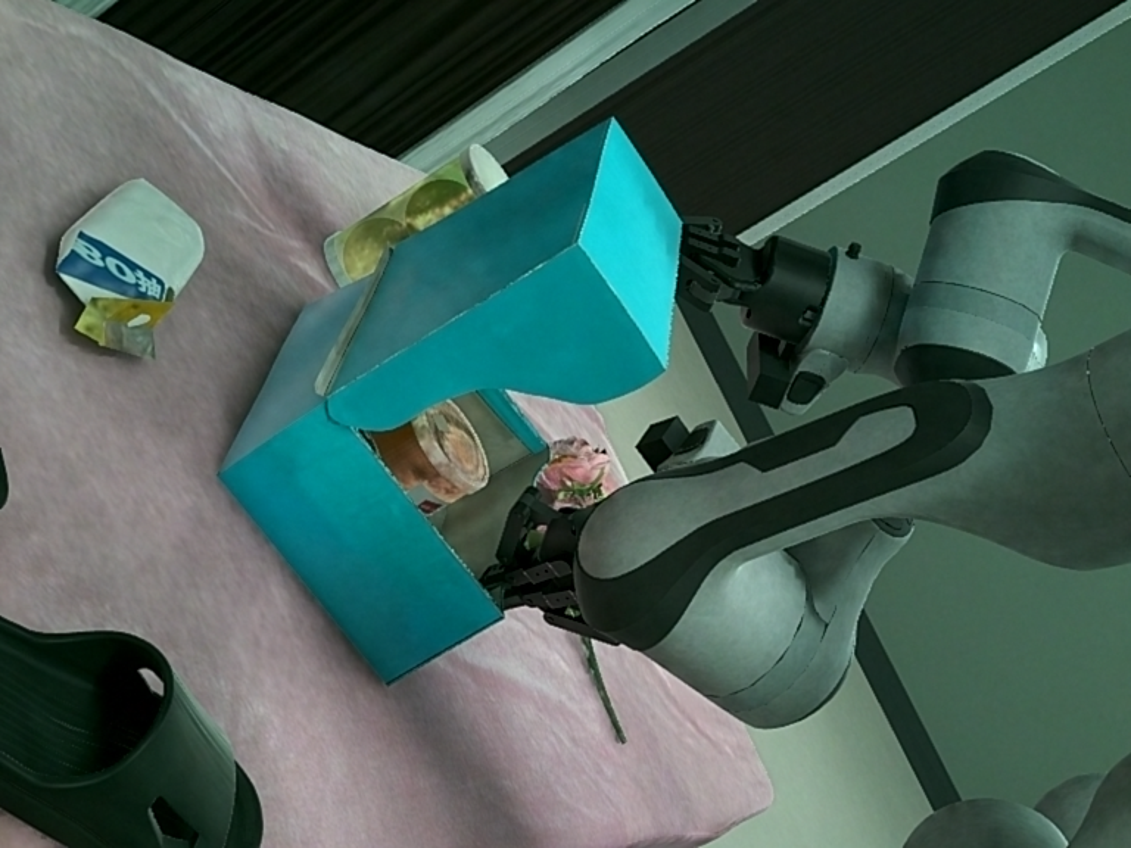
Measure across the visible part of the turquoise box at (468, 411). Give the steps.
Real size ≈ 35.7 cm
Opposite edges: (285, 559), (680, 240)
Size in the image = √((680 - 285)² + (559 - 240)²) = 508 px
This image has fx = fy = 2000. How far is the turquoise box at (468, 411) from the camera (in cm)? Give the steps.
Depth = focal length · real size / size in the image = 2000 · 35.7 / 508 = 140.6 cm
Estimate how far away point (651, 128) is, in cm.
284.4
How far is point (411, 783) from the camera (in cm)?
133.8
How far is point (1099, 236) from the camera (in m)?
1.43
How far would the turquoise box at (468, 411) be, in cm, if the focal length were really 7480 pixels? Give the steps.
Depth = focal length · real size / size in the image = 7480 · 35.7 / 508 = 525.7 cm
